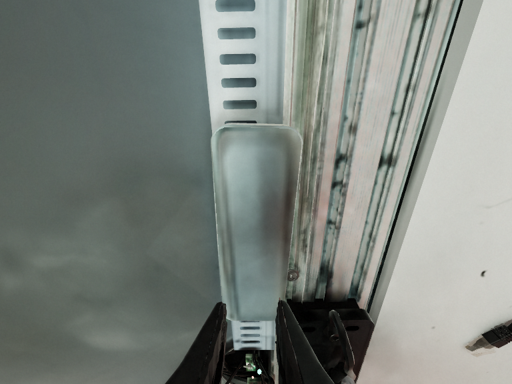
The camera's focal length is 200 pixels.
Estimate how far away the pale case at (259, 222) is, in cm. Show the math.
True size ~ 4.7 cm
Endpoints: (216, 221), (293, 223)
Size in pixels = sqrt((293 - 216)**2 + (223 - 221)**2) = 77 px
Distance from the camera = focal length * true size / size in pixels = 200 * 4.7 / 77 = 12.2 cm
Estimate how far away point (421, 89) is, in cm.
11.2
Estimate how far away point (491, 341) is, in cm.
18.4
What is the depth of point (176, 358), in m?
0.217
